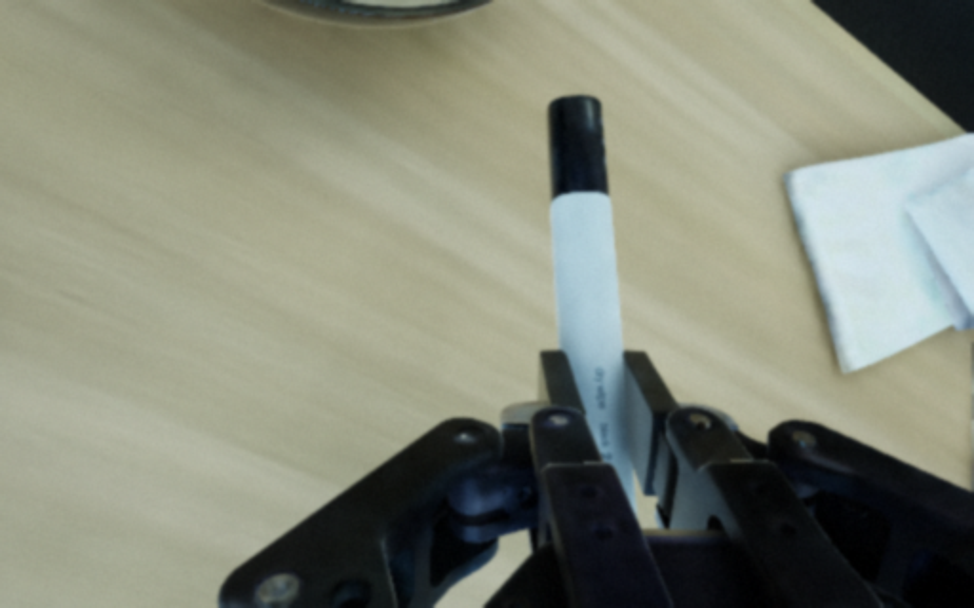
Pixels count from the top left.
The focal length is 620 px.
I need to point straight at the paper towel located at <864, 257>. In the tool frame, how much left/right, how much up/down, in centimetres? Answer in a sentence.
The sideways and vertical offset from the gripper's axis to the paper towel located at <864, 257> is 18.8 centimetres right and 1.0 centimetres down.
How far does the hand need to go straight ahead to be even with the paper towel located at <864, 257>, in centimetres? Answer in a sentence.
Along the gripper's pointing direction, the paper towel located at <864, 257> lies ahead of the fingertips by 18.1 centimetres.
